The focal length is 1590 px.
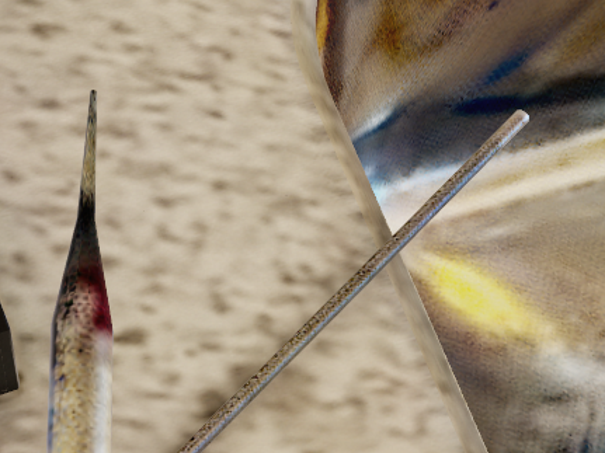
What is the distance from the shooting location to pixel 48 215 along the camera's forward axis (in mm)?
386

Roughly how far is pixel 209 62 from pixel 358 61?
13.0 centimetres

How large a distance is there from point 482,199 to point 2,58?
25.1 centimetres

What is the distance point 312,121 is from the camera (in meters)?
0.41

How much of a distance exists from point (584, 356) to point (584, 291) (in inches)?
1.09

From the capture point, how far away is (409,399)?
1.206ft

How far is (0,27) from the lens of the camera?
41.6cm

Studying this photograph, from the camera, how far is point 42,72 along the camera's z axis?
1.342 ft

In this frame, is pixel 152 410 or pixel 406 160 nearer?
pixel 152 410

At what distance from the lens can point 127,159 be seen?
0.40 m

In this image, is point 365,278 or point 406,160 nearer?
point 365,278

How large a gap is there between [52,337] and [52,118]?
0.20 m

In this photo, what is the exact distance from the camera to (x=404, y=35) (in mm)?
544

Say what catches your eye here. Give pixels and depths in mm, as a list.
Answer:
- thin rod (395, 247): 384 mm

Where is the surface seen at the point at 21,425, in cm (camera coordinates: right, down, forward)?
(-6.3, 4.5, 35.7)

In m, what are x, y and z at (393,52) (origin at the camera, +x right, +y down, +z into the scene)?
(0.031, -0.059, 0.549)

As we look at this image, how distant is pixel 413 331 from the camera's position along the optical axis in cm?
37.7
